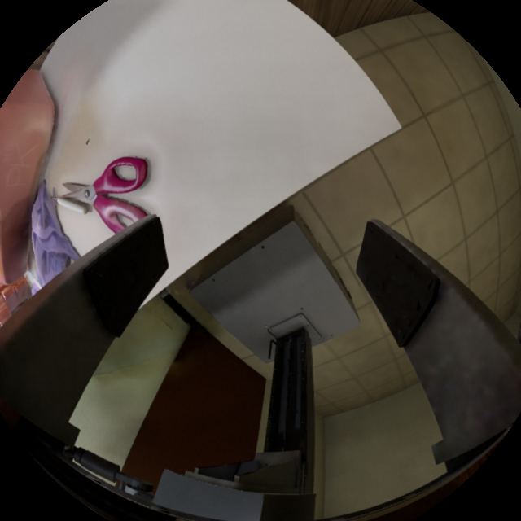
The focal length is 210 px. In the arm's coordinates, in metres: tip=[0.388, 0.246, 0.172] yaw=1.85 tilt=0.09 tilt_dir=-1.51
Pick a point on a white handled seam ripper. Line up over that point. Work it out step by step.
White handled seam ripper: at (85, 209)
Going straight down, the gripper lands at: (274, 202)
Gap right in the picture ≈ -0.208 m
Gap up in the picture ≈ 0.003 m
Picture right, in the arm's axes = (cos(yaw), sin(yaw)) = (cos(1.85), sin(1.85)) = (-0.276, 0.961)
Picture up, in the arm's axes = (-sin(yaw), cos(yaw)) = (-0.961, -0.276)
Move = gap right × picture right + gap up × picture up = -0.208 × (-0.276, 0.961) + 0.003 × (-0.961, -0.276) = (0.055, -0.201) m
Goal = tip + move = (0.388, 0.246) + (0.055, -0.201) = (0.443, 0.045) m
Length of the move = √(0.055² + (-0.201)²) = 0.208 m
Lined up before moving (within 0.02 m)? 0.208 ≥ 0.02, so no
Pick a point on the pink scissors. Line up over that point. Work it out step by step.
Pink scissors: at (107, 204)
Going straight down, the gripper lands at: (274, 202)
Gap right in the picture ≈ -0.166 m
Gap up in the picture ≈ 0.005 m
Picture right, in the arm's axes = (cos(yaw), sin(yaw)) = (cos(1.85), sin(1.85)) = (-0.276, 0.961)
Picture up, in the arm's axes = (-sin(yaw), cos(yaw)) = (-0.961, -0.276)
Move = gap right × picture right + gap up × picture up = -0.166 × (-0.276, 0.961) + 0.005 × (-0.961, -0.276) = (0.041, -0.161) m
Goal = tip + move = (0.388, 0.246) + (0.041, -0.161) = (0.429, 0.085) m
Length of the move = √(0.041² + (-0.161)²) = 0.166 m
Lined up before moving (within 0.02 m)? 0.166 ≥ 0.02, so no
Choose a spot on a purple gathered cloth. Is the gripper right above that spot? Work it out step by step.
Purple gathered cloth: at (50, 251)
Going straight down, the gripper lands at: (274, 202)
Gap right in the picture ≈ -0.340 m
Gap up in the picture ≈ -0.053 m
Picture right, in the arm's axes = (cos(yaw), sin(yaw)) = (cos(1.85), sin(1.85)) = (-0.276, 0.961)
Picture up, in the arm's axes = (-sin(yaw), cos(yaw)) = (-0.961, -0.276)
Move = gap right × picture right + gap up × picture up = -0.340 × (-0.276, 0.961) + (-0.053) × (-0.961, -0.276) = (0.145, -0.312) m
Goal = tip + move = (0.388, 0.246) + (0.145, -0.312) = (0.533, -0.066) m
Length of the move = √(0.145² + (-0.312)²) = 0.344 m
Lined up (within 0.02 m)? 0.344 ≥ 0.02, so no
